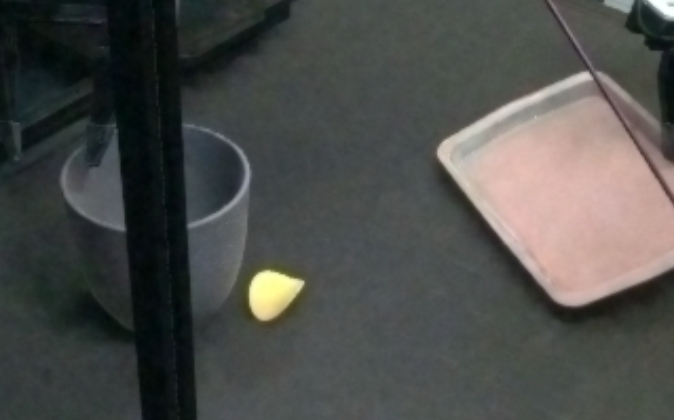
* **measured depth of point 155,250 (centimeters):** 62.4
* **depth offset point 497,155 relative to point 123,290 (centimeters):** 20.0
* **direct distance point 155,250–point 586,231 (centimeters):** 49.4
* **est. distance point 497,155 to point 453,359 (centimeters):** 22.0
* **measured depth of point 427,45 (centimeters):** 130.0
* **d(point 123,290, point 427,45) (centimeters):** 47.4
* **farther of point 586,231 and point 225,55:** point 225,55
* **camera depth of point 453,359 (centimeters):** 96.8
